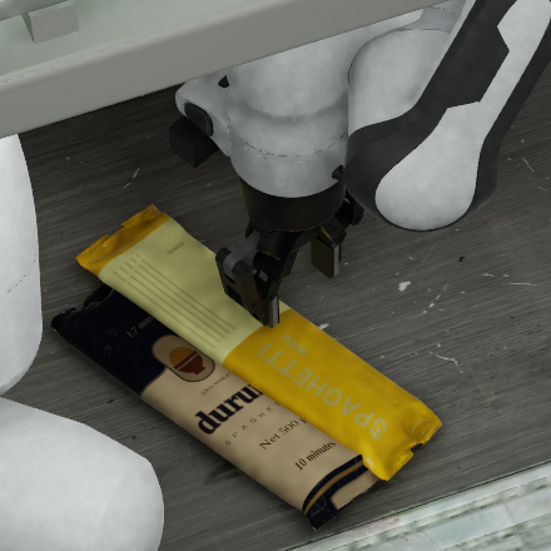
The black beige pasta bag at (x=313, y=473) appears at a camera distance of 2.31 meters.
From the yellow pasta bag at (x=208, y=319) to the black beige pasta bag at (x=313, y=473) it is 0.16 meters.
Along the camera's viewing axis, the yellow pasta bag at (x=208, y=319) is 2.40 meters out.
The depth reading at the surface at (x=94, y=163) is 2.55 meters.
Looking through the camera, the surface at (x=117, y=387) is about 2.41 meters away.
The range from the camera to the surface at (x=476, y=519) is 2.32 meters.
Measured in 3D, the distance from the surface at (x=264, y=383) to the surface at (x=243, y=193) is 0.17 meters.
